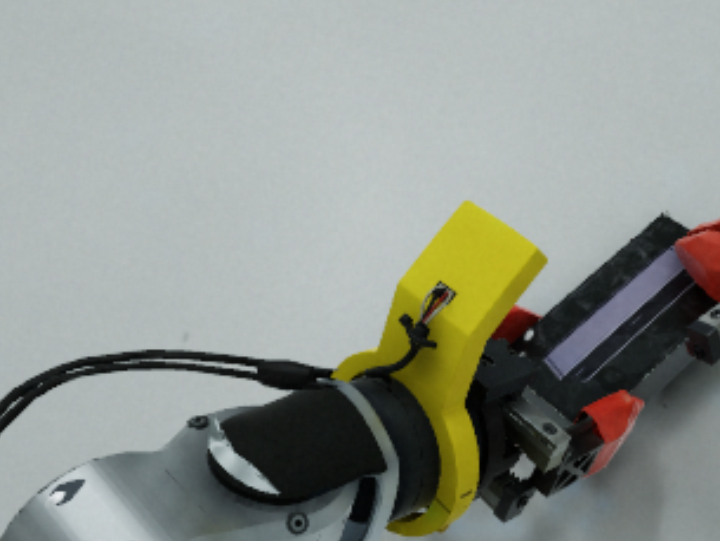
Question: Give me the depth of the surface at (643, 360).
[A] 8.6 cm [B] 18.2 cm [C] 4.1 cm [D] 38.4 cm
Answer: D

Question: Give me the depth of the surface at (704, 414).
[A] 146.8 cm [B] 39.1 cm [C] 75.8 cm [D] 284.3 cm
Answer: B

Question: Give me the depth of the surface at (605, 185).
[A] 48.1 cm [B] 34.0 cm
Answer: A

